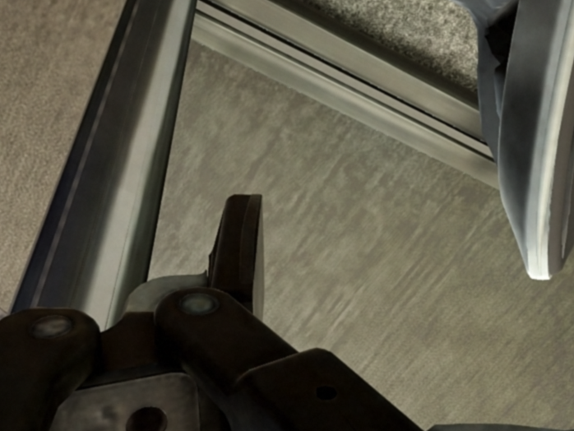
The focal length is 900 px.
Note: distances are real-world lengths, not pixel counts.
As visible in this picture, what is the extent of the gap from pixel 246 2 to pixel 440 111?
14.15 inches

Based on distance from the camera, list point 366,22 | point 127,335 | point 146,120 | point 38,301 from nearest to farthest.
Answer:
point 127,335 → point 38,301 → point 146,120 → point 366,22

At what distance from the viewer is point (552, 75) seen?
8.30 inches

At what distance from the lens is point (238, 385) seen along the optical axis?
100 millimetres

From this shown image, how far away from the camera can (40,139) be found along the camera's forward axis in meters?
1.550

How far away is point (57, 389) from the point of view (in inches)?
4.19

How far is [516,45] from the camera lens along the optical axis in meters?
0.221

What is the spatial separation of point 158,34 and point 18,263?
0.802m

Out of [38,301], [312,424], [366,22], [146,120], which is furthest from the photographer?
[366,22]

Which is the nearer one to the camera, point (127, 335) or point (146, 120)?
point (127, 335)

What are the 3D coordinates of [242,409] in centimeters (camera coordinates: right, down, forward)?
(-0.5, 2.2, 10.1)

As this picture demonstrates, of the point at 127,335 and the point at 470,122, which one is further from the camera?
the point at 470,122

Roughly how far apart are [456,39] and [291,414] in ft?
4.656

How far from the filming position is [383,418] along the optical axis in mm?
92

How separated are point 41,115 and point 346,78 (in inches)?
20.70

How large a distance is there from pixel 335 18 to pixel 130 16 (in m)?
0.388

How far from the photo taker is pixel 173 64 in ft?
3.341

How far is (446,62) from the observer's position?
1474mm

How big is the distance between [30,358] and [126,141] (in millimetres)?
758

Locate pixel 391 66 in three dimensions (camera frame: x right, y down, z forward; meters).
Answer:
(0.164, -0.233, 1.402)

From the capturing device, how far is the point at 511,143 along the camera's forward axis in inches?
9.18

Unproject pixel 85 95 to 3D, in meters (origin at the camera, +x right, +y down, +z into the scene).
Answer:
(-0.338, -0.202, 1.501)
